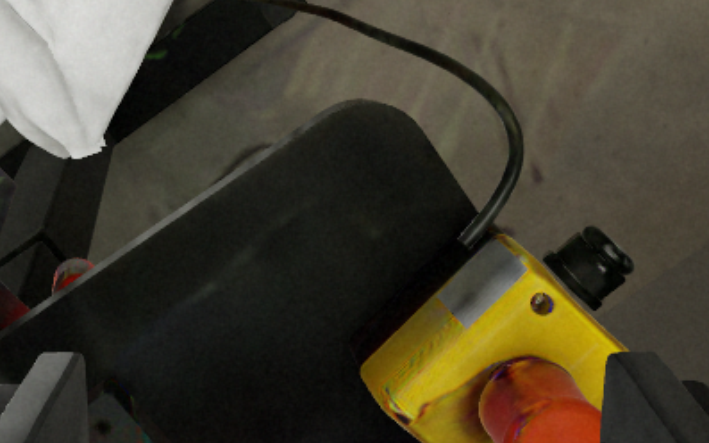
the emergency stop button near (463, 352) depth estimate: 15.3 in
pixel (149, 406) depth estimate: 17.4 in
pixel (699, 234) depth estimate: 55.4 in
